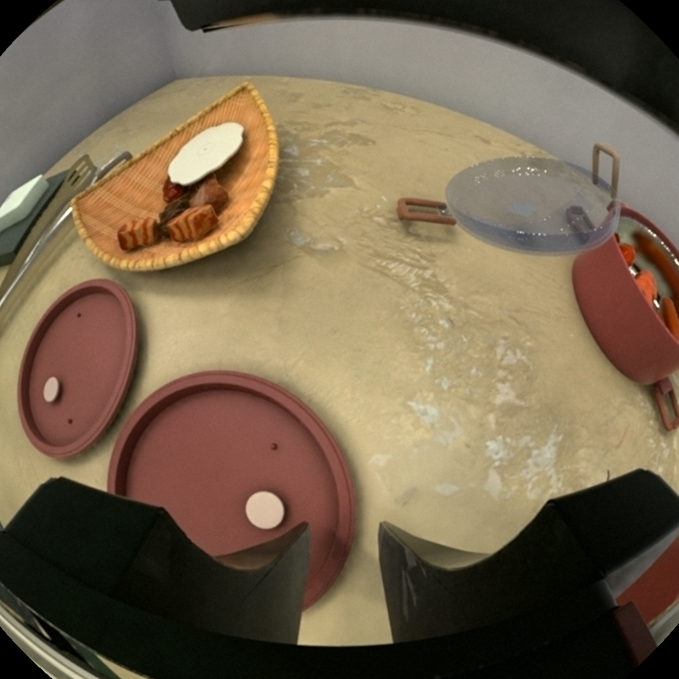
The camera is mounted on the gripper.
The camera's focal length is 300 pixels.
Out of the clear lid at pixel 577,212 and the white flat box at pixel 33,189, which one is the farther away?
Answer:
The white flat box.
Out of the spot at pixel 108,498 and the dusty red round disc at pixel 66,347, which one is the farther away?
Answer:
The dusty red round disc at pixel 66,347.
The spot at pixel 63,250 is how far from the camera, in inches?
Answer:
Approximately 8.9 in.
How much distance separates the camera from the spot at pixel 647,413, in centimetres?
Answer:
Approximately 15.2 cm.
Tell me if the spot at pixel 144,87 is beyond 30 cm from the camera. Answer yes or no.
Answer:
Yes.
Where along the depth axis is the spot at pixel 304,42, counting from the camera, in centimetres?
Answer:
Approximately 32.1 cm.
